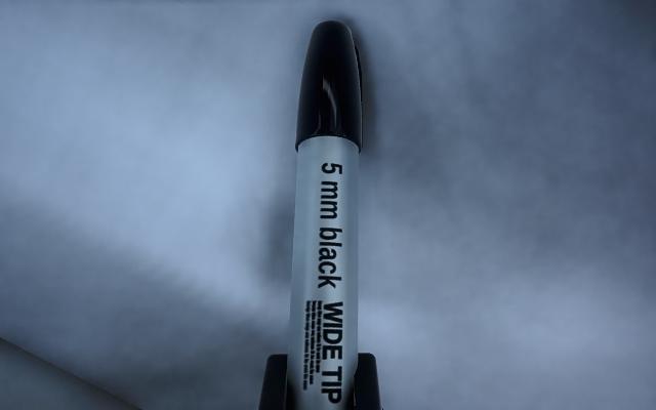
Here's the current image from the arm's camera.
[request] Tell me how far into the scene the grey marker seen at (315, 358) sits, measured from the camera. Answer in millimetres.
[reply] 115
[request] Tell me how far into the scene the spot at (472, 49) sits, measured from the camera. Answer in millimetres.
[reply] 165
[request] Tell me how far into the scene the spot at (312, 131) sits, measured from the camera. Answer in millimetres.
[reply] 136
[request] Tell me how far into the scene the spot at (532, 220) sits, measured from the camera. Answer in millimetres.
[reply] 170
